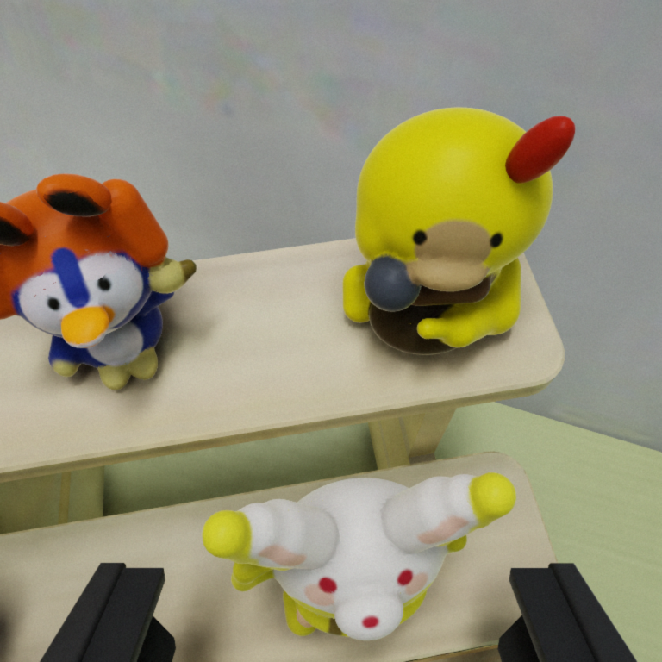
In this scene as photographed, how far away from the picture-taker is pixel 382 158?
0.103 meters

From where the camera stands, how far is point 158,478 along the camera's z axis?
0.268m

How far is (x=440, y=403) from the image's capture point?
0.130 metres

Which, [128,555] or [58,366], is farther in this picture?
[128,555]

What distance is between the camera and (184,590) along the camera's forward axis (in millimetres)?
155

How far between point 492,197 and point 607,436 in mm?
226

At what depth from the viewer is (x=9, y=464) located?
121 millimetres

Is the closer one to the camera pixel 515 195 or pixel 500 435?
pixel 515 195

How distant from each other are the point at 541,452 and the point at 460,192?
213 millimetres

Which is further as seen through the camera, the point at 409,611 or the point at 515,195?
the point at 409,611

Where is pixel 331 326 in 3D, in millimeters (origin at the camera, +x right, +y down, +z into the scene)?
(0, -1, 138)

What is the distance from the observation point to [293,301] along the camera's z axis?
0.466 ft

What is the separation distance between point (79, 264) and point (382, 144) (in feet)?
0.202

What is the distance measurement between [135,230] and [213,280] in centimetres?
4.3

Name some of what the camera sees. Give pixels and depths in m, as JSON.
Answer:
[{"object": "yellow figurine", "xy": [449, 175], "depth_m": 0.095}]

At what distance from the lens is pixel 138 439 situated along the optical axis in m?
0.124

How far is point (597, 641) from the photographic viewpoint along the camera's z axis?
3.45 inches

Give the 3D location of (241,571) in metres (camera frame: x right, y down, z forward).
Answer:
(-0.019, 0.050, 0.114)
